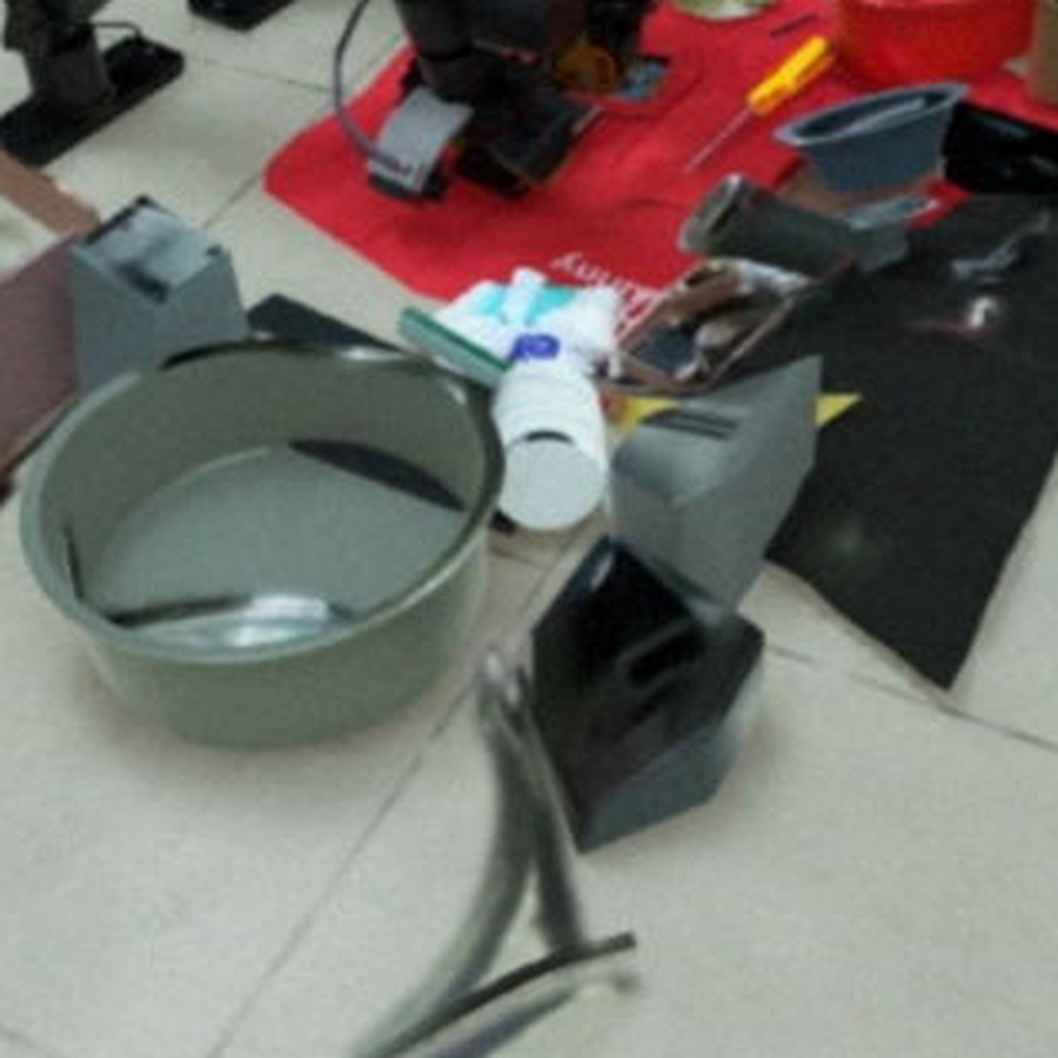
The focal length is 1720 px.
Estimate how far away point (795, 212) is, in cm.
111.0
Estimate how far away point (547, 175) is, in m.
1.248
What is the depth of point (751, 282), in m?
1.193
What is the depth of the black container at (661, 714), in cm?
97.0
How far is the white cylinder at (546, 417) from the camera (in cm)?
109.6
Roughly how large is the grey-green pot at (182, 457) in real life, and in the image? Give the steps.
True size ~ 26.0 cm
Edge pixels: (20, 544), (485, 544)
Apparent size = 485 - 20 = 465 px
